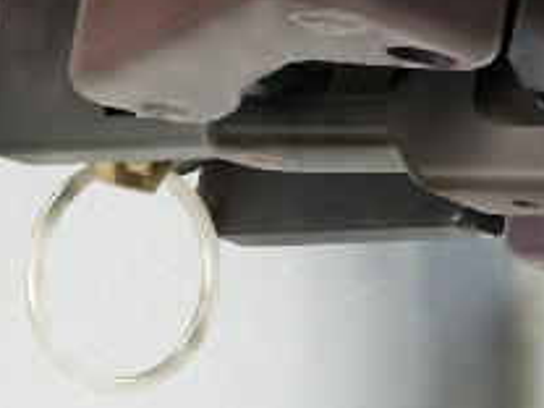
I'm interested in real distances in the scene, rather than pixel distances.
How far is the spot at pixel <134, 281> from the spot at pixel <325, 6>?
11.3 inches
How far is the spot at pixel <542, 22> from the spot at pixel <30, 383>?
10.1 inches
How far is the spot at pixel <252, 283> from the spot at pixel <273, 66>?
10.6 inches
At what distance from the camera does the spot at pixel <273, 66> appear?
17.8 inches
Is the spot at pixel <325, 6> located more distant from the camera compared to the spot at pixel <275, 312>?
No
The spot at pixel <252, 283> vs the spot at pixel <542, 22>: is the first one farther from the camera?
Yes
